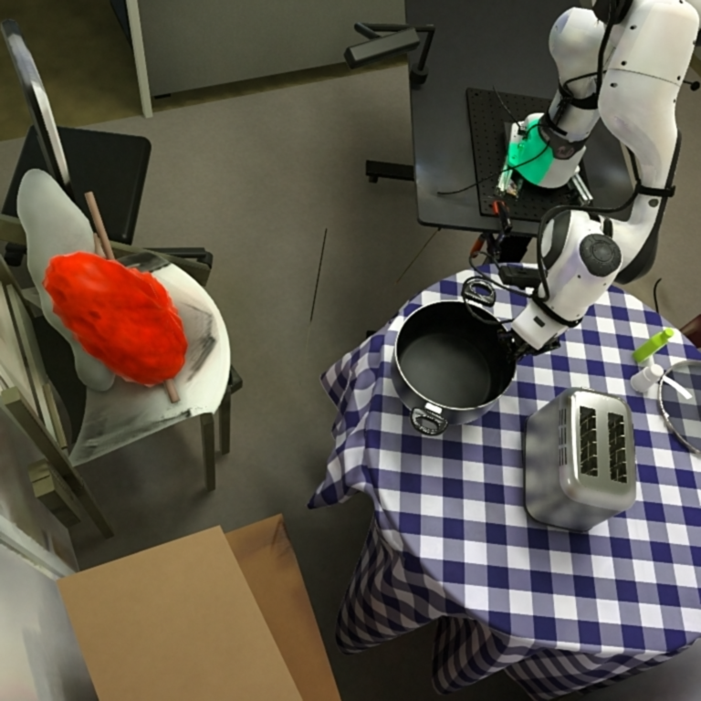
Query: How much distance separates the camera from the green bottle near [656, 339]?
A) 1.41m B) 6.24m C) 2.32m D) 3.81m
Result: A) 1.41m
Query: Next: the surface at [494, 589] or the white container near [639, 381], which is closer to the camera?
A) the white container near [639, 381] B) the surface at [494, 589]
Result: B) the surface at [494, 589]
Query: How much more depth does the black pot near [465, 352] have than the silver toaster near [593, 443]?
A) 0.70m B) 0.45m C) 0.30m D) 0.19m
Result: D) 0.19m
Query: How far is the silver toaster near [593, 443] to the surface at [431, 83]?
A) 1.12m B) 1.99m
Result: A) 1.12m
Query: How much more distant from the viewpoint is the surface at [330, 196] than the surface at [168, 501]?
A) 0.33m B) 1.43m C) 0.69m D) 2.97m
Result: C) 0.69m
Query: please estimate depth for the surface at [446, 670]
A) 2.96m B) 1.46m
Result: B) 1.46m
